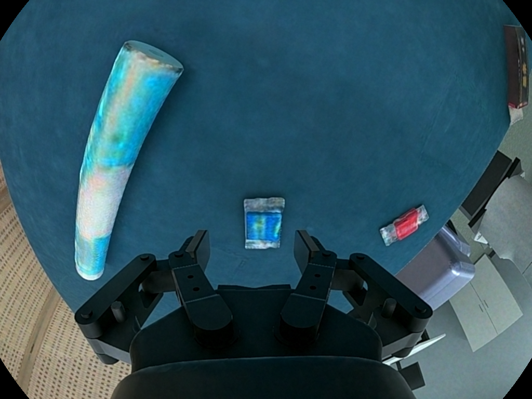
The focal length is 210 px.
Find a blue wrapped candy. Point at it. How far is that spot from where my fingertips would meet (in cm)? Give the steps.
Where the fingertips would meet: at (252, 243), depth ≈ 15.2 cm
Blue wrapped candy: at (264, 220), depth ≈ 20.7 cm
Forward = object depth - fingertip depth = 20.7 - 15.2 = 5.5 cm
Right of the fingertips ≈ 0.9 cm
Down from the fingertips ≈ -1.1 cm
Straight-line distance = sqrt(forward^2 + right^2 + down^2) = sqrt(5.5^2 + 0.9^2 + (-1.1)^2) = 5.7 cm
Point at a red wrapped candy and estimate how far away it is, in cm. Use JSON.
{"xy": [397, 227], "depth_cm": 23.0}
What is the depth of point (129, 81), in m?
0.094
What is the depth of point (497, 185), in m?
0.220
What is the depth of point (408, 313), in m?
0.060
